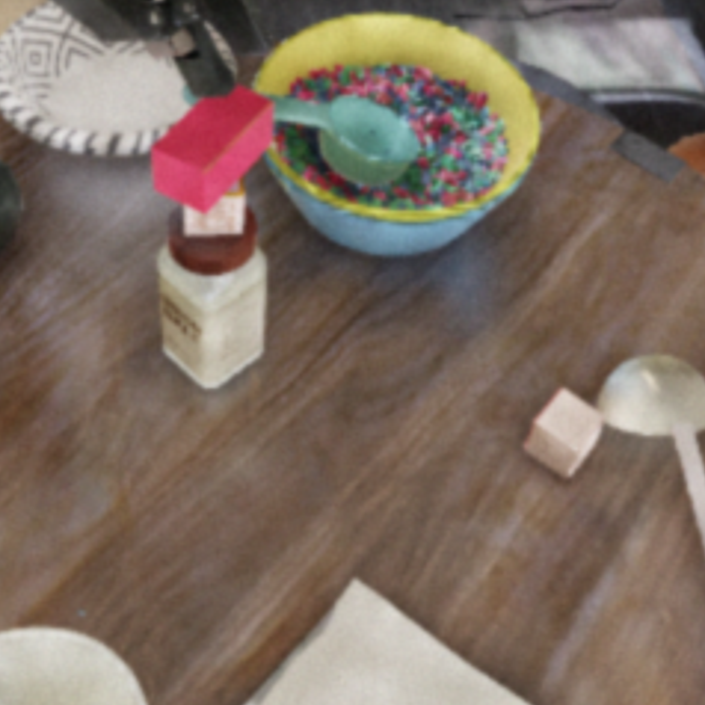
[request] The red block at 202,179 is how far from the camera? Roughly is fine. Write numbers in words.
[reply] fifty-three centimetres
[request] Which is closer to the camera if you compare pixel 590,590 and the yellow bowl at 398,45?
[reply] pixel 590,590
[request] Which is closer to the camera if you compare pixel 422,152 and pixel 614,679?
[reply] pixel 614,679
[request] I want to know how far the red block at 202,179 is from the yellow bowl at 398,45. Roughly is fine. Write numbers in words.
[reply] twenty-seven centimetres
